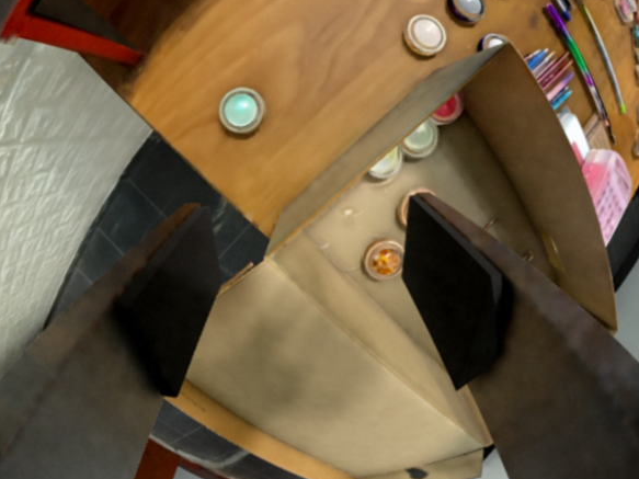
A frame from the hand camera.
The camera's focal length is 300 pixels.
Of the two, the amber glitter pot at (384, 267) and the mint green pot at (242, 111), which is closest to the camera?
The mint green pot.
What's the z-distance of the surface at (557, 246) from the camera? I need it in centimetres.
25.1 cm.
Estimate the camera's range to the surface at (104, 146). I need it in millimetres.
682 mm.
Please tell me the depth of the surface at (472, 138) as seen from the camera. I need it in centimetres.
24.5 cm.
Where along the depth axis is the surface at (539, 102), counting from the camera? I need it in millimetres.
140 mm.
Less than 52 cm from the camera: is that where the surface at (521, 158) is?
Yes.
